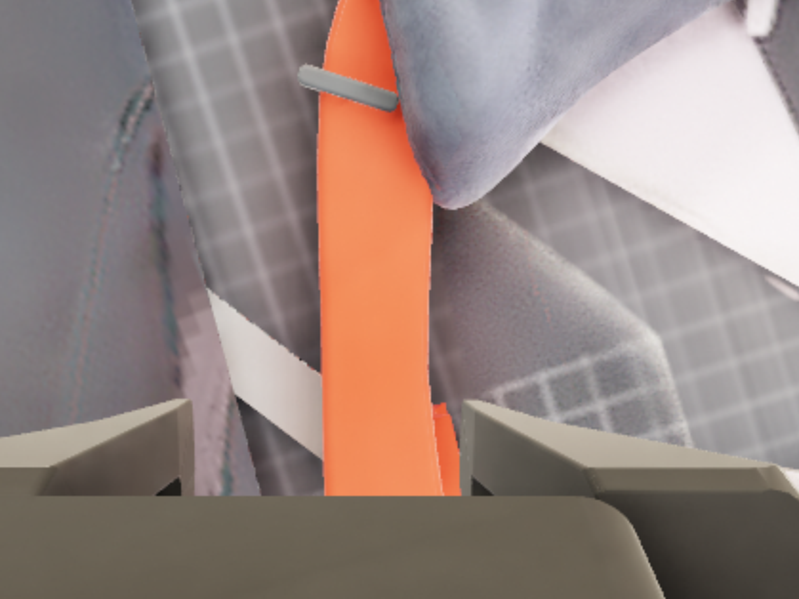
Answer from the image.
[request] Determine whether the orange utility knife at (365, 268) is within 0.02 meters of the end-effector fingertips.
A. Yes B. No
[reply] B
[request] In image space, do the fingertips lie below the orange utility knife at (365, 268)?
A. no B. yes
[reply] B
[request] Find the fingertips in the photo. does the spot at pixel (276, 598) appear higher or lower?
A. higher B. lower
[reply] B
